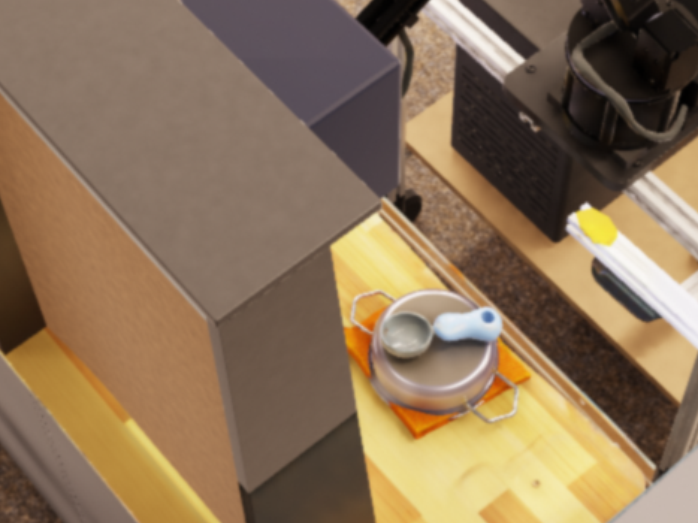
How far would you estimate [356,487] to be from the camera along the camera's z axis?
93.5 centimetres

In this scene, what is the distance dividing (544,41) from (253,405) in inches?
32.20

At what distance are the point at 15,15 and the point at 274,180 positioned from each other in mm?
146

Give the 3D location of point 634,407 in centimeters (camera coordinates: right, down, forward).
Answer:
(29.7, 15.2, 182.0)

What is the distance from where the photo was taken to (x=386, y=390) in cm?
123.5

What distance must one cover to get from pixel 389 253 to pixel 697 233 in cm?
23.0

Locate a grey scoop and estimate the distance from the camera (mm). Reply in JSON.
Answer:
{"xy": [413, 332], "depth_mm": 1227}

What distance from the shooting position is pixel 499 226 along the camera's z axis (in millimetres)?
1734

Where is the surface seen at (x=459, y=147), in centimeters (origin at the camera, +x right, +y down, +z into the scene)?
(11.2, -11.6, 176.0)

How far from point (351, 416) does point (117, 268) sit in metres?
0.20

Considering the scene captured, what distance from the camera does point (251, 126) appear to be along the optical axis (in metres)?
0.73

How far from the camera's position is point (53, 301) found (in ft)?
3.96

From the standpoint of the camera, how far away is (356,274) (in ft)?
4.26

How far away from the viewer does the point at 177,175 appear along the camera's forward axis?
716mm

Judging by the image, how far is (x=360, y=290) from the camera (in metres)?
1.29
